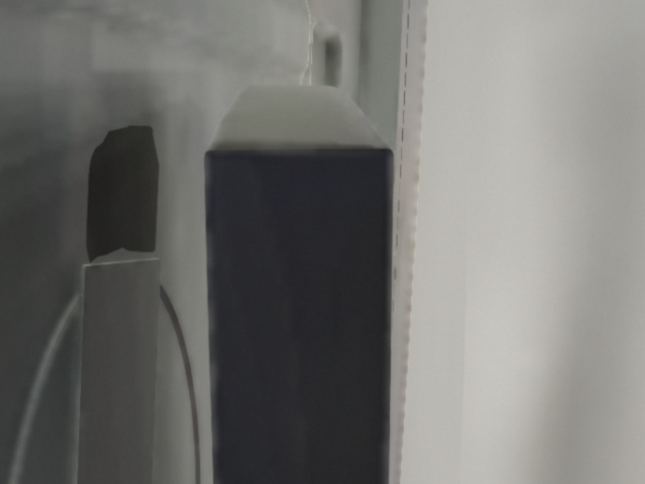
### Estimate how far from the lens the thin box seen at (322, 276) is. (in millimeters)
116 mm or so.

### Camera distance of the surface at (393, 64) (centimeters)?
About 29.6 cm from the camera.

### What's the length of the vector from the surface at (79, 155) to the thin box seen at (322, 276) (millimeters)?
It comes to 82 mm.

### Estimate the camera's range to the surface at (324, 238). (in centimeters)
Looks like 11.6 cm.

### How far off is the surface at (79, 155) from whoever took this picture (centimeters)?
Roughly 18.5 cm from the viewpoint.

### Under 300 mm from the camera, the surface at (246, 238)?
yes

